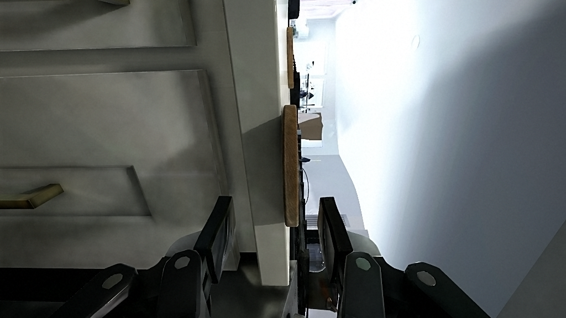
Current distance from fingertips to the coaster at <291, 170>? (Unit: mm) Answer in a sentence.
Distance from the claw tips to the coaster at <291, 170> is estimated at 23 millimeters.

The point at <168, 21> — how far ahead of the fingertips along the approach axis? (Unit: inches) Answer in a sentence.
The gripper's remaining advance to be level with the point at <168, 21> is 2.7 inches.

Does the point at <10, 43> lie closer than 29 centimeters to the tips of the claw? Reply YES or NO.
YES

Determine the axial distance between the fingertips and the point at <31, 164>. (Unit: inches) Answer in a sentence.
Looking down the gripper's axis, the fingertips are behind the point at <31, 164> by 2.8 inches.

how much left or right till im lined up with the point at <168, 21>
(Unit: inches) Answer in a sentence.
The side-to-side move that centers the gripper on the point at <168, 21> is 2.9 inches left.

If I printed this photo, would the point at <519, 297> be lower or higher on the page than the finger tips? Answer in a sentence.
In the photo, the point at <519, 297> appears lower than the finger tips.

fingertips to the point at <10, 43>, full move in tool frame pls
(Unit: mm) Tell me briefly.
Move 192 millimeters left, 87 millimeters up and 74 millimeters forward.

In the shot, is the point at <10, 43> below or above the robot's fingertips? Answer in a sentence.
The point at <10, 43> appears above the robot's fingertips in the shot.

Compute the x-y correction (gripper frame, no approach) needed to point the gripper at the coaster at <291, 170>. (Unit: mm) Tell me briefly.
It's 9 millimeters right and 16 millimeters up.

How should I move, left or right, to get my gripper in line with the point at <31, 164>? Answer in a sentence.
To reach the point at <31, 164>, the hand has to go left.

